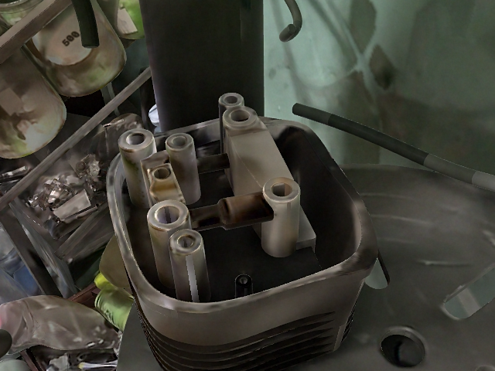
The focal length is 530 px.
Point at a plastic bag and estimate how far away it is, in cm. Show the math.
Location: (41, 317)
Edge pixels: (58, 296), (61, 350)
Size in the image = √((61 − 58)² + (350 − 296)²) = 54 px
Real size ≈ 7.6 cm
Distance from the camera = focal length × real size / size in the image = 530 × 7.6 / 54 = 74.6 cm
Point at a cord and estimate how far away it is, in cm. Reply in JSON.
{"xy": [286, 36], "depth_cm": 45.1}
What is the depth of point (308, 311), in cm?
22.6
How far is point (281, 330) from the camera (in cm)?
22.4
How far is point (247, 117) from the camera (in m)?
0.256
